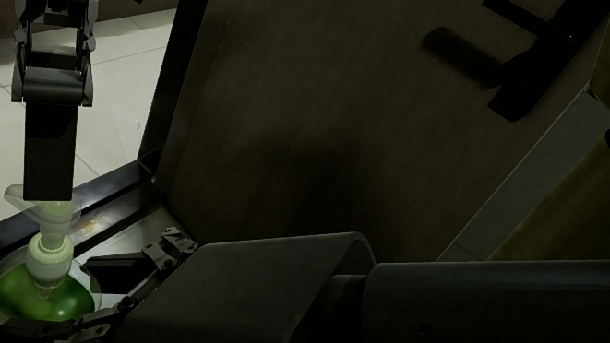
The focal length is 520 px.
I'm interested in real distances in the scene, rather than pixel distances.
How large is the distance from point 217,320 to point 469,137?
78.6 cm

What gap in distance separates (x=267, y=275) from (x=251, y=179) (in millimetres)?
1049

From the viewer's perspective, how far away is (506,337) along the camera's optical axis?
17.0 centimetres

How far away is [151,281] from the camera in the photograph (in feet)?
0.935

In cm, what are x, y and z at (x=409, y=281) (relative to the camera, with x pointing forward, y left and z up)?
(19.4, -3.7, -3.9)

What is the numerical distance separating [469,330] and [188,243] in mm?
183

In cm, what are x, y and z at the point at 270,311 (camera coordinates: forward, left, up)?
(20.3, 1.4, -5.4)

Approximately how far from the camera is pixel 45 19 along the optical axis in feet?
0.711

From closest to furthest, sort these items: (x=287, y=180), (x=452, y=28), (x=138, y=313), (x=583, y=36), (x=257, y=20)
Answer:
(x=138, y=313), (x=583, y=36), (x=452, y=28), (x=257, y=20), (x=287, y=180)

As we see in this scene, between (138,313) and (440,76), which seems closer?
(138,313)

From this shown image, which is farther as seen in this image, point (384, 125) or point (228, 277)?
point (384, 125)

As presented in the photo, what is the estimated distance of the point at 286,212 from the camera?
4.042ft

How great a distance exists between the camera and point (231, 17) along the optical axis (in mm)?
1166

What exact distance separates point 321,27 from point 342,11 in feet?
0.189

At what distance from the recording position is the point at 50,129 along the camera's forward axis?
0.231 m

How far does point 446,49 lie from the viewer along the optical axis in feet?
2.951

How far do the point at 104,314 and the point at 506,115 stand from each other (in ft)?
2.518

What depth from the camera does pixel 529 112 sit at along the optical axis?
849 mm

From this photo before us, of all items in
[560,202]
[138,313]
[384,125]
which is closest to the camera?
[138,313]

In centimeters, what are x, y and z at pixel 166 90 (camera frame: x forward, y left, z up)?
(135.7, 37.7, 21.9)

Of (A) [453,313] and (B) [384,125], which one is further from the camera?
(B) [384,125]

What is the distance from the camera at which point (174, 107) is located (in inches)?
53.62

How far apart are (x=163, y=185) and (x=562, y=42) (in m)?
1.098
